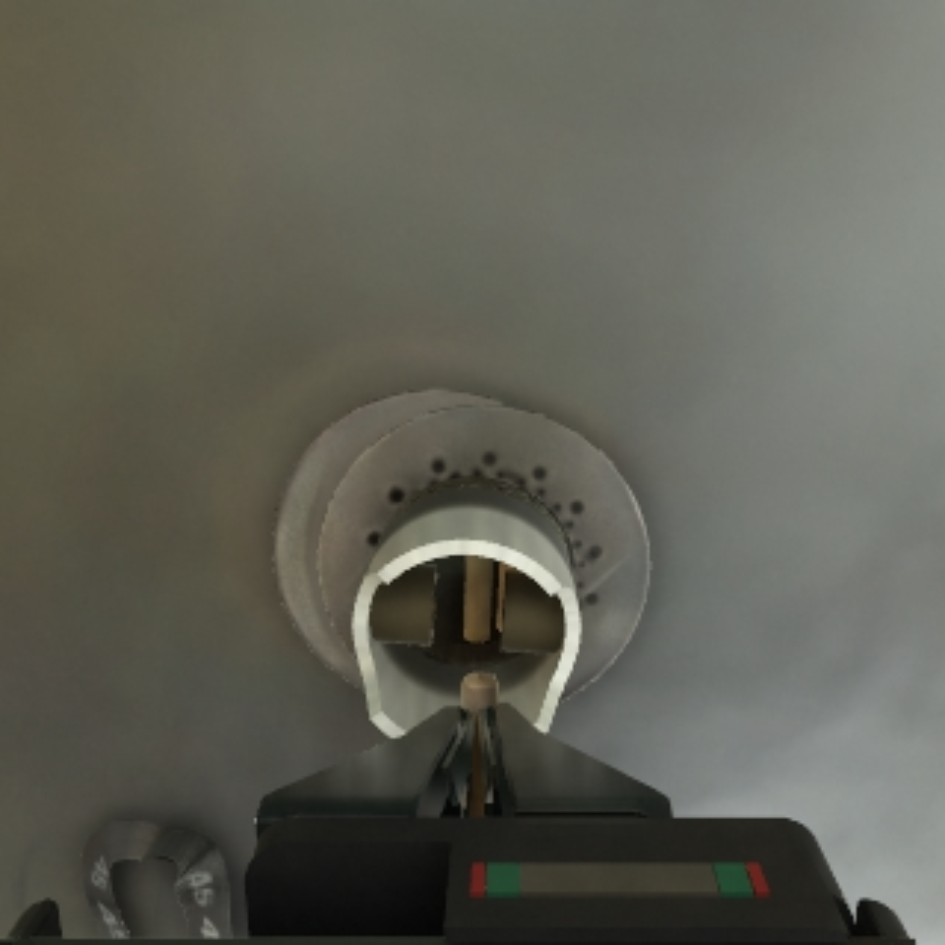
Question: How far would my fingertips travel in a straight line to get to the light brown rod at pixel (482, 577)? Measure in cm.
Answer: approx. 6.5 cm

Question: How far would my fingertips travel in a straight line to get to the flat ring disc at pixel (494, 450)? Measure in cm.
Answer: approx. 9.4 cm

